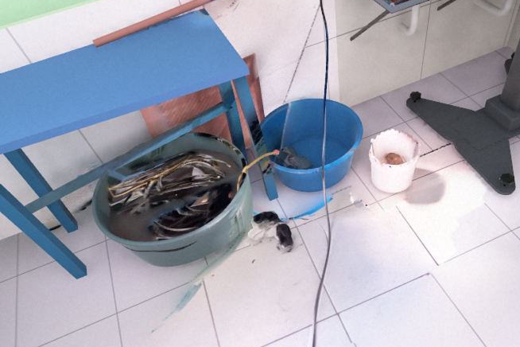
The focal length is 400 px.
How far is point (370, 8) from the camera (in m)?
2.089
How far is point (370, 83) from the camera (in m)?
2.448
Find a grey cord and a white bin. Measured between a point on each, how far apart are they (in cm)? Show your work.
Grey cord: at (323, 172), depth ~ 189.9 cm
White bin: at (385, 182), depth ~ 199.9 cm
Offset across the image ~ 31.5 cm
Depth offset = 199.9 - 189.9 = 10.0 cm
Straight-line distance = sqrt(offset across the image**2 + depth offset**2) = sqrt(31.5**2 + 10.0**2) = 33.0 cm
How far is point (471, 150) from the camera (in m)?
2.110
